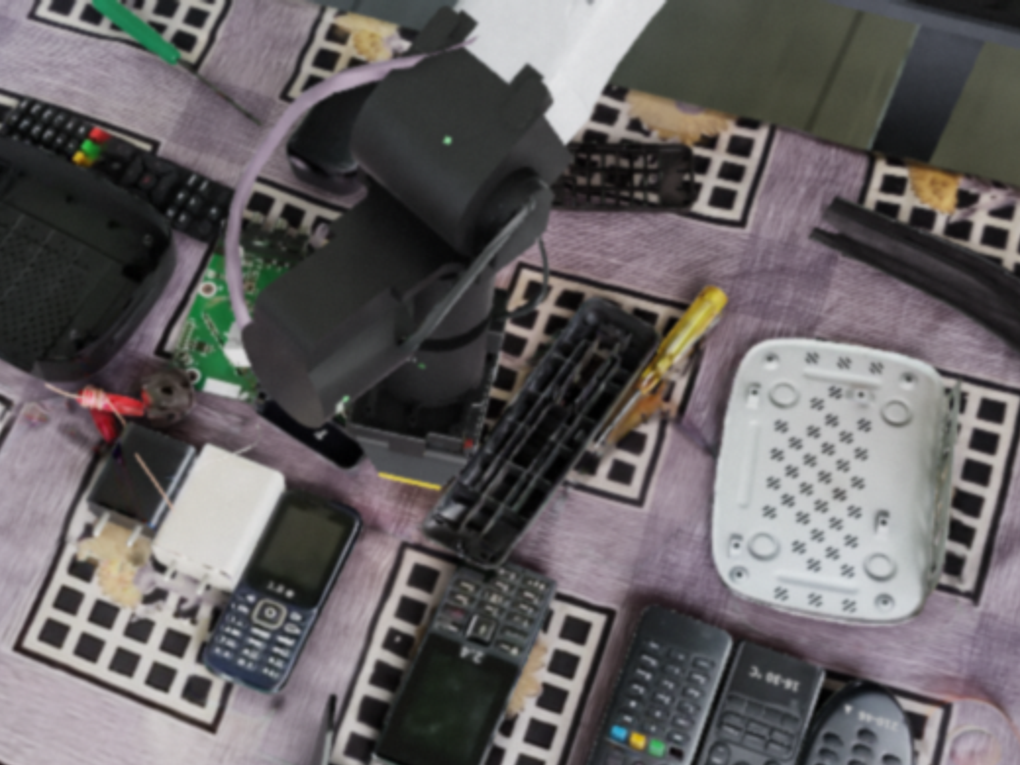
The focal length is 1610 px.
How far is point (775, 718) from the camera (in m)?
0.839
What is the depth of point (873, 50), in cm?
189.7
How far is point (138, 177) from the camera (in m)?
1.008
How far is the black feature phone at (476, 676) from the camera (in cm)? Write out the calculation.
Real size ≈ 5.6 cm
Edge pixels: (418, 651), (513, 692)
Size in the image = √((513 − 418)² + (692 − 651)²) = 103 px
Distance = focal length × real size ÷ size in the image = 1610 × 5.6 ÷ 103 = 87.5 cm
